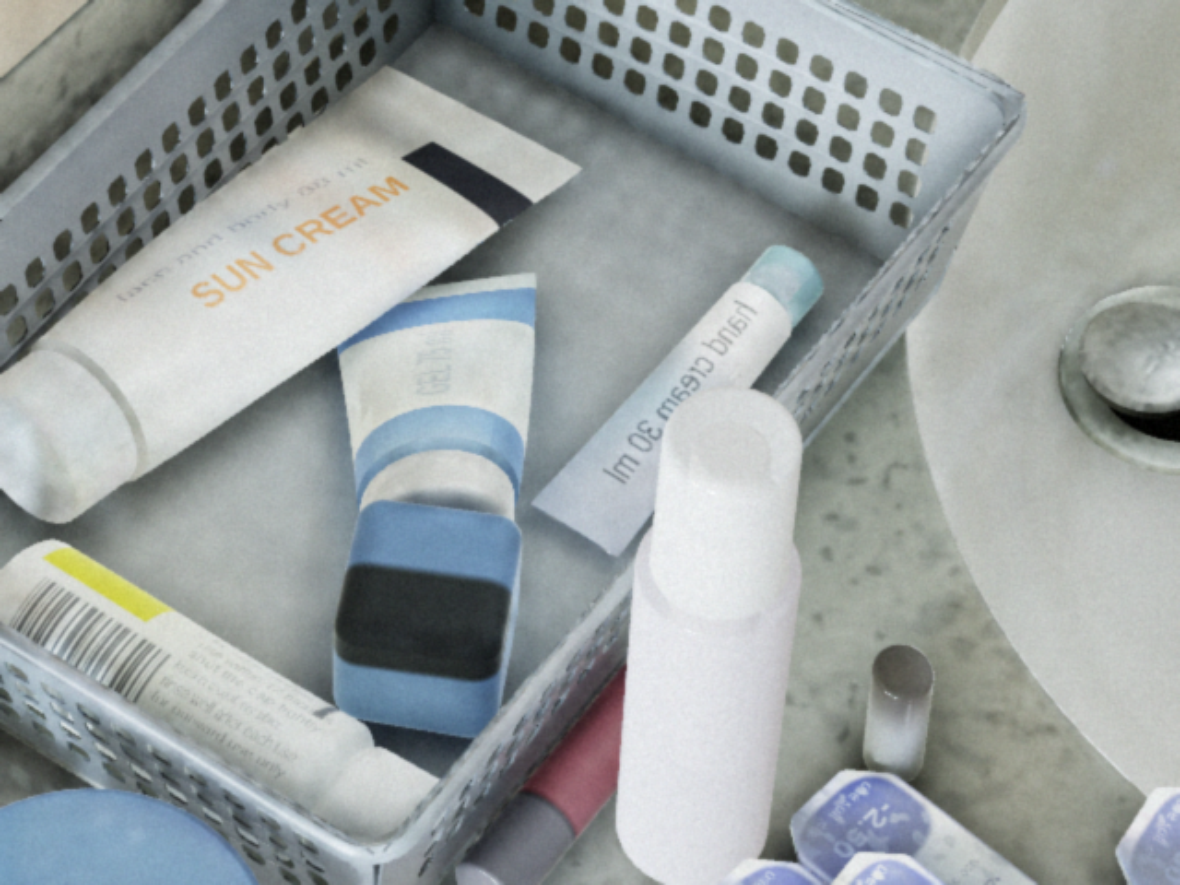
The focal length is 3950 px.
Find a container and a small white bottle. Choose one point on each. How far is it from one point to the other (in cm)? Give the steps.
Container: at (460, 609), depth ≈ 75.5 cm
Small white bottle: at (714, 823), depth ≈ 74.2 cm
Difference across the image ≈ 6.3 cm
Depth difference = 75.5 - 74.2 = 1.3 cm
Straight-line distance = √(difference across the image² + depth difference²) = √(6.3² + 1.3²) = 6.4 cm
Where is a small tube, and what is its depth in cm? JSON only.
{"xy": [766, 306], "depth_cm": 82.6}
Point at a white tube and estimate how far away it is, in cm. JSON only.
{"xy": [378, 146], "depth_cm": 85.6}
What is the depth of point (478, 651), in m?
0.752
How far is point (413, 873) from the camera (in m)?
0.738
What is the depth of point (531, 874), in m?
0.756
